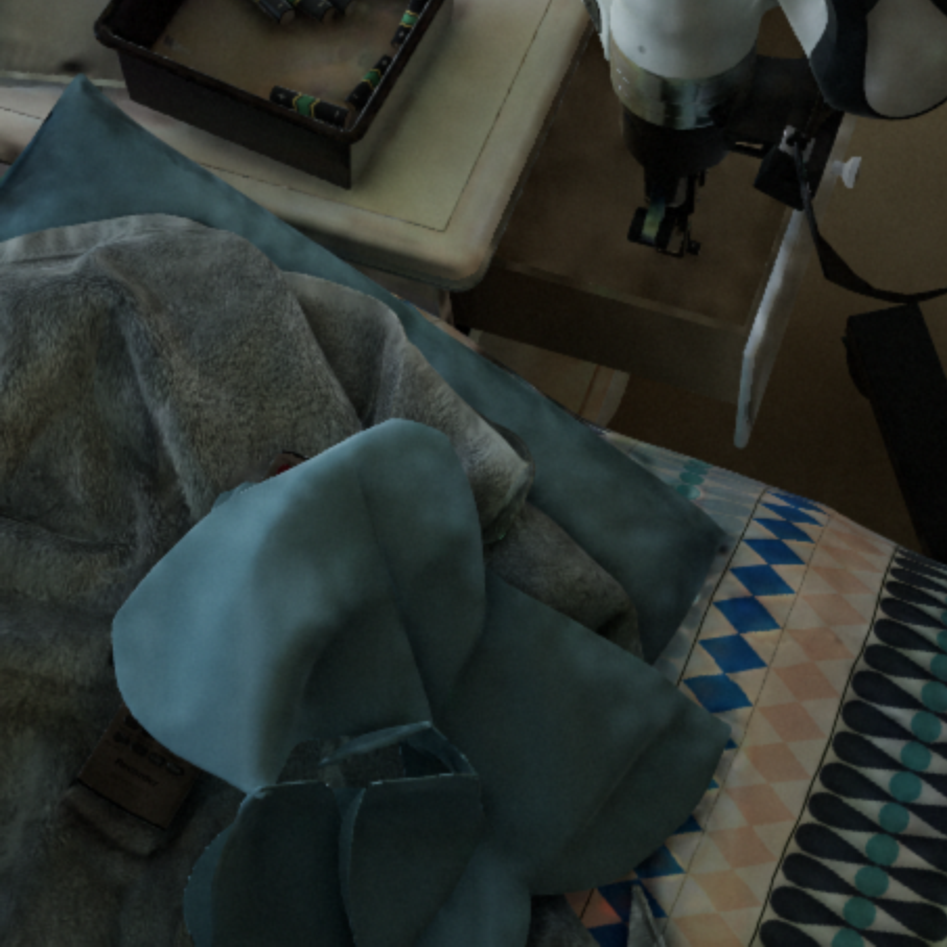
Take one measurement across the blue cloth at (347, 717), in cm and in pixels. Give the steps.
Real size ≈ 24.7 cm
Edges: (177, 543), (530, 904)
Size in pixels = √((530 − 177)² + (904 − 543)²) = 505 px
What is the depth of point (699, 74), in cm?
102.9
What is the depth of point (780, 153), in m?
1.06
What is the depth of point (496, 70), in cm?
114.3
